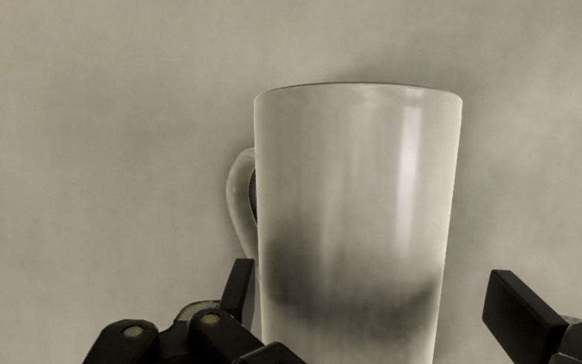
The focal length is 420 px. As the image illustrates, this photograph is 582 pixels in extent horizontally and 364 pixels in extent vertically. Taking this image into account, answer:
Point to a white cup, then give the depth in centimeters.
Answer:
[350, 190], 13.9 centimeters

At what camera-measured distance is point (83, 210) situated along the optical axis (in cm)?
27.0

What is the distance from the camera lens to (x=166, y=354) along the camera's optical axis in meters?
0.103

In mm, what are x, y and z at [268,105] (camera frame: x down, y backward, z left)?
(-28, -155, 8)

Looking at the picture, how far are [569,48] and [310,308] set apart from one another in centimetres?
16.6

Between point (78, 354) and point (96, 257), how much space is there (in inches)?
2.50

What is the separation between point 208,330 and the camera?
104 millimetres

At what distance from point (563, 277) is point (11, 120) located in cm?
34.5

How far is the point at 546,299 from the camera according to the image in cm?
19.0

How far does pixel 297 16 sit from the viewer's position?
0.234 metres

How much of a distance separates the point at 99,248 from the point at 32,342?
8.4cm

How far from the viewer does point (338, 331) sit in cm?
14.4

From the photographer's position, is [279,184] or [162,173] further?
[162,173]

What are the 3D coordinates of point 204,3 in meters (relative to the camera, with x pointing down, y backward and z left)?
(-0.106, -0.251, 0.051)

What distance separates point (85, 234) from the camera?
26.9 centimetres

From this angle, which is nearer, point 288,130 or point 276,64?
point 288,130

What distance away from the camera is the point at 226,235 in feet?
0.785

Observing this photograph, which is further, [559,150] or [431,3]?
[431,3]
